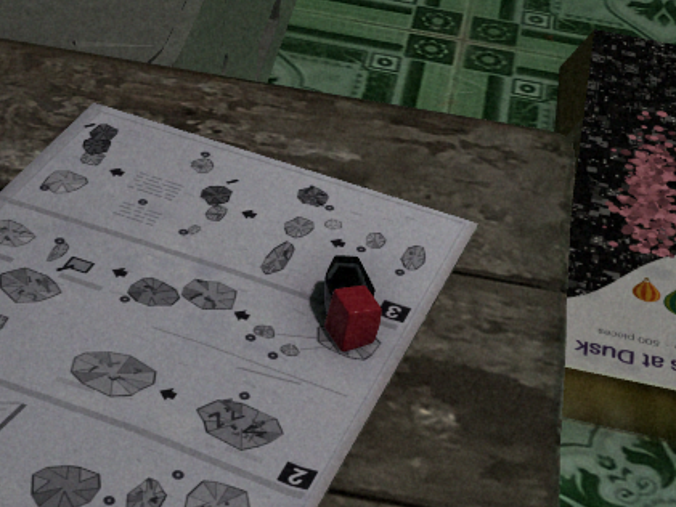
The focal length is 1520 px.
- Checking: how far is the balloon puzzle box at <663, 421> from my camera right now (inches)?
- 32.2 in
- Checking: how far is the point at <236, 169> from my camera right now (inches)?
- 18.8 in
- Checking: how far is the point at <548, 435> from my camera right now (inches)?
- 15.9 in
